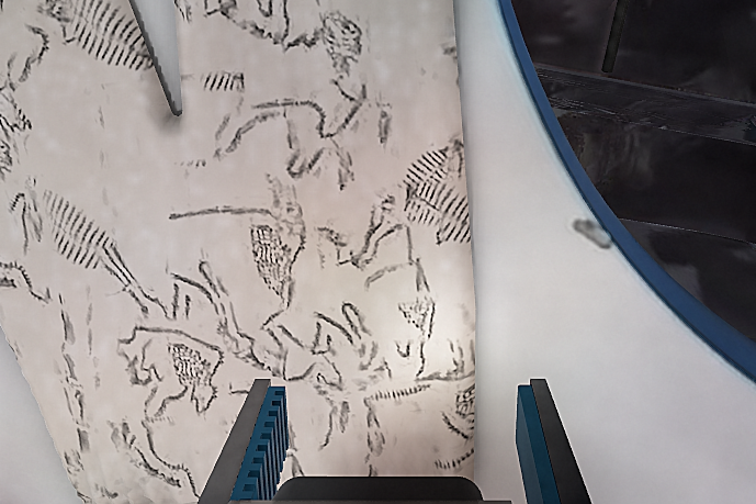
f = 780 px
Input: Required end-effector translation to pixel (470, 234)?
Output: 2.1 cm right, 1.3 cm up and 8.2 cm forward
Input: Is pixel (376, 436) less than 6 cm from where the fingers end? Return a boolean.
Output: false
